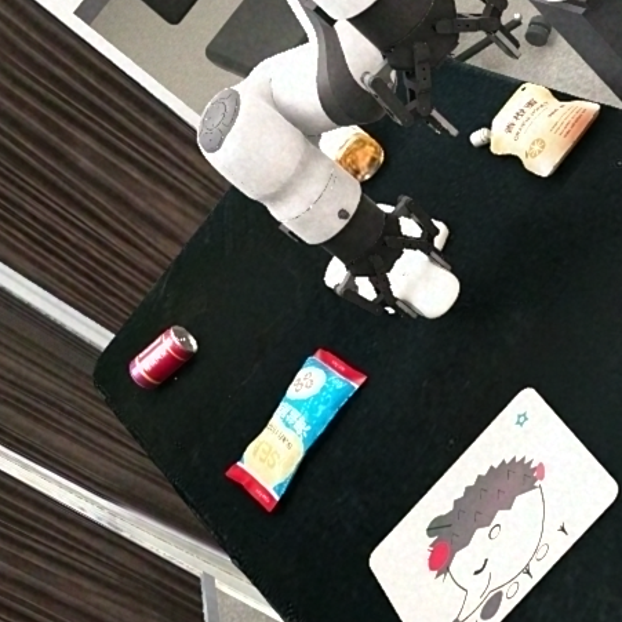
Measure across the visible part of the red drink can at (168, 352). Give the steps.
Actual size: about 10.3 cm
Opposite edges: (135, 381), (190, 334)
Size in pixels = sqrt((190 - 135)^2 + (381 - 334)^2) = 72 px
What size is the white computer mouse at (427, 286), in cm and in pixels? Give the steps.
Actual size: about 5.9 cm
Opposite edges: (412, 308), (443, 267)
Size in pixels = sqrt((443 - 412)^2 + (308 - 267)^2) = 51 px
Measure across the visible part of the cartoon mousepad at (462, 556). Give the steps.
Actual size: about 25.9 cm
Opposite edges: (402, 621), (575, 437)
Size in pixels = sqrt((575 - 402)^2 + (621 - 437)^2) = 253 px
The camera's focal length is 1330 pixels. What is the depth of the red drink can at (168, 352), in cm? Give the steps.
Distance from the camera = focal length * actual size / size in pixels = 1330 * 10.3 / 72 = 190.3 cm
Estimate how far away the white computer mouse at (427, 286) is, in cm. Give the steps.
Distance from the camera = focal length * actual size / size in pixels = 1330 * 5.9 / 51 = 153.9 cm
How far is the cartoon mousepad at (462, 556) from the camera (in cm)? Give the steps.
Distance from the camera = focal length * actual size / size in pixels = 1330 * 25.9 / 253 = 136.2 cm
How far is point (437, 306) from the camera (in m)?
1.52
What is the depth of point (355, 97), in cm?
135.9
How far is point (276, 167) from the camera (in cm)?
137.2
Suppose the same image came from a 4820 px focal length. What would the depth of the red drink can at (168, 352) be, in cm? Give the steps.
Distance from the camera = focal length * actual size / size in pixels = 4820 * 10.3 / 72 = 689.5 cm
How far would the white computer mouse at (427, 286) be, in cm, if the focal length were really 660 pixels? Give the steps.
Distance from the camera = focal length * actual size / size in pixels = 660 * 5.9 / 51 = 76.4 cm
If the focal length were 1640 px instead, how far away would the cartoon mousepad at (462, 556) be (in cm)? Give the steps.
Distance from the camera = focal length * actual size / size in pixels = 1640 * 25.9 / 253 = 167.9 cm
